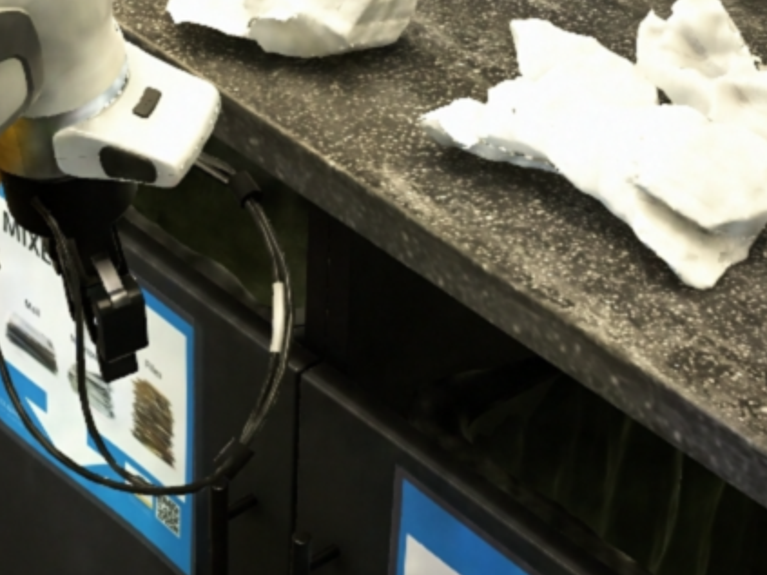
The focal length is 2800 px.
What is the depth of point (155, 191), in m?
2.145
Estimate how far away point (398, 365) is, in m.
1.756
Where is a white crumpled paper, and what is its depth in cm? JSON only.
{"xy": [689, 218], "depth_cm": 150.7}
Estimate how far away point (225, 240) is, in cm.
219.9
